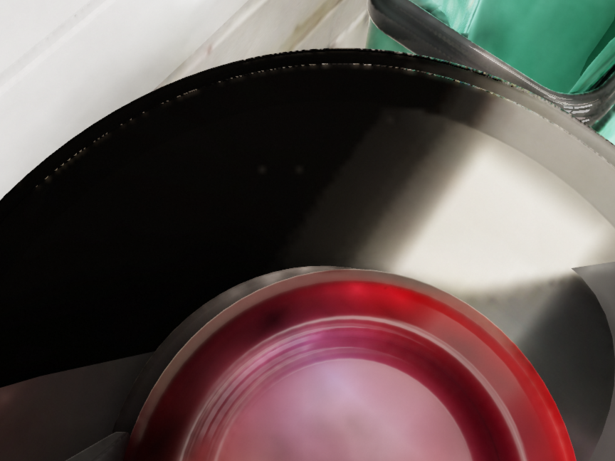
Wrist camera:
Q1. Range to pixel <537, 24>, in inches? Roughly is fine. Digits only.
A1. 18

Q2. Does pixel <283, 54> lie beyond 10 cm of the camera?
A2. yes

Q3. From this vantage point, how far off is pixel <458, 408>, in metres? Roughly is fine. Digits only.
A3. 0.10

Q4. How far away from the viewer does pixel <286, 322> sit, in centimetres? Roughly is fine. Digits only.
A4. 10

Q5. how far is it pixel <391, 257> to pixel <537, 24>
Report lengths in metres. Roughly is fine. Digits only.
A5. 0.41

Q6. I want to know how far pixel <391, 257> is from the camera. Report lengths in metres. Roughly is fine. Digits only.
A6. 0.15

